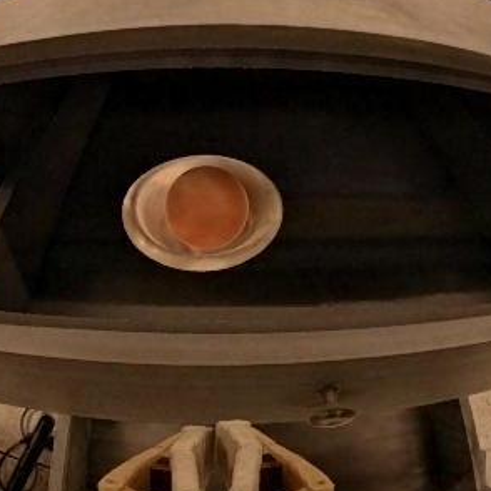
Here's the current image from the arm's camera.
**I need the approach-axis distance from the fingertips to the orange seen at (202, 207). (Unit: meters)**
about 0.129 m

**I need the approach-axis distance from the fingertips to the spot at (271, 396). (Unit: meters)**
about 0.053 m

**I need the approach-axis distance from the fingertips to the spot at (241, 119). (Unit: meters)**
about 0.321 m

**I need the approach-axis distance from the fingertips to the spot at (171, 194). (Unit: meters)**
about 0.145 m

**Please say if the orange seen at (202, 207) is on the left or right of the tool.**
left

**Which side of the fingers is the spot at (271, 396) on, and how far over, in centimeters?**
3.6 cm right

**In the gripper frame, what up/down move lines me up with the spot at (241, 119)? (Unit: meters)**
0.300 m up

